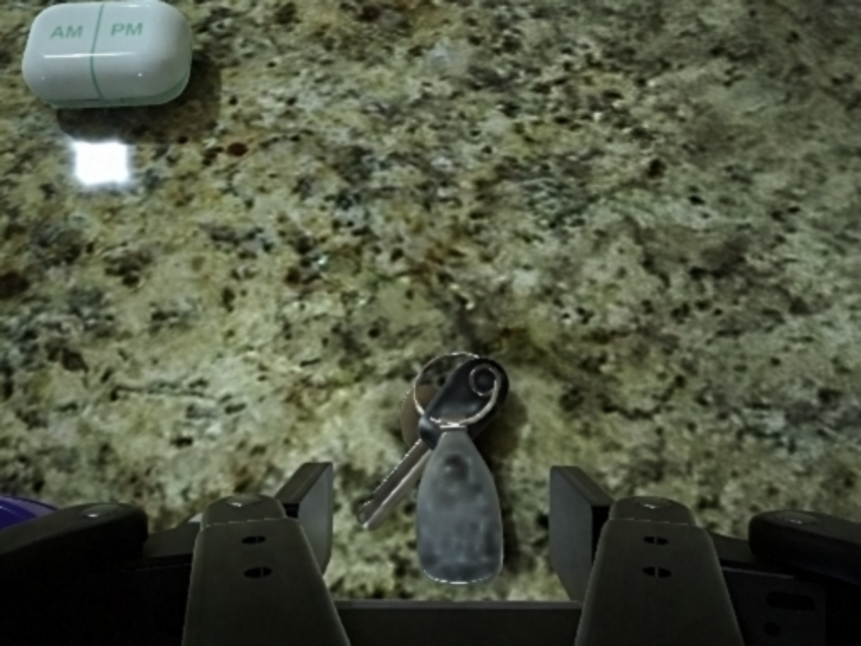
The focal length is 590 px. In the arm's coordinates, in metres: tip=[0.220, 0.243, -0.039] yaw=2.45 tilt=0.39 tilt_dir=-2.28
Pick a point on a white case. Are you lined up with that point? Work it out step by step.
White case: pixel (73, 52)
Going straight down, the gripper lands at: (437, 519)
Error right in the image ≈ -0.133 m
Error up in the image ≈ 0.160 m
Image right, in the arm's axes = (cos(yaw), sin(yaw)) = (cos(2.45), sin(2.45)) = (-0.770, 0.638)
Image up, in the arm's axes = (-sin(yaw), cos(yaw)) = (-0.638, -0.770)
Move = error right × image right + error up × image up = -0.133 × (-0.770, 0.638) + 0.160 × (-0.638, -0.770) = (0.000, -0.208) m
Goal = tip + move = (0.220, 0.243) + (0.000, -0.208) = (0.220, 0.035) m
Distance to move = √(0.000² + (-0.208)²) = 0.208 m
Lined up (within 0.02 m)? 0.208 ≥ 0.02, so no
